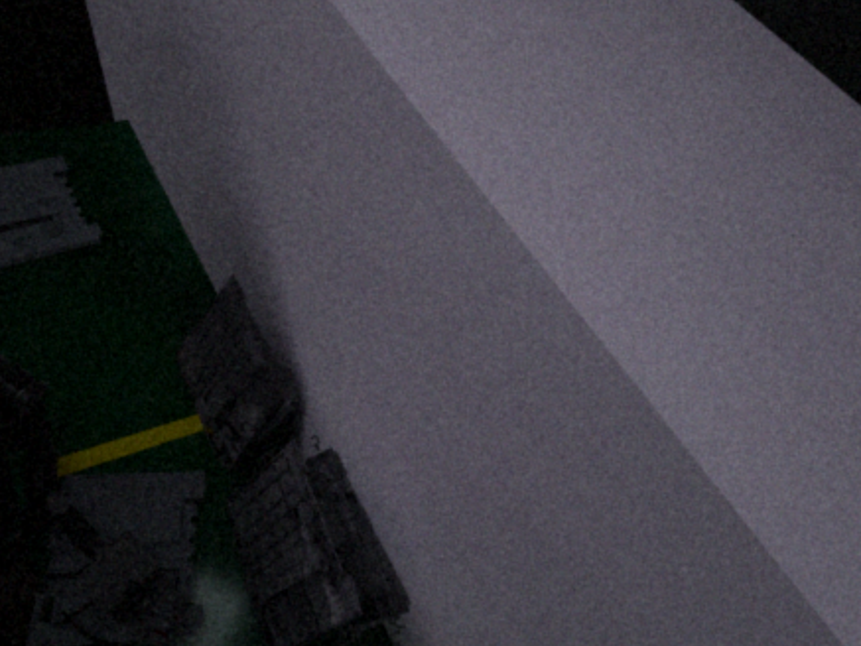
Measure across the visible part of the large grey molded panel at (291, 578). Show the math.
Physical size ≈ 41.4 cm
Edges: (254, 472), (312, 639)
Size in the image = √((312 - 254)² + (639 - 472)²) = 177 px
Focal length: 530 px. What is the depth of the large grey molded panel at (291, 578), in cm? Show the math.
Distance from the camera = focal length × physical size / size in the image = 530 × 41.4 / 177 = 124.0 cm
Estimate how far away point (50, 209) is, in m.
1.84
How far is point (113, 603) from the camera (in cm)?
121.4
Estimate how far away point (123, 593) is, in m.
1.23
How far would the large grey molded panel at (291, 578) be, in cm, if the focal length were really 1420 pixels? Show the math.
Distance from the camera = focal length × physical size / size in the image = 1420 × 41.4 / 177 = 332.1 cm
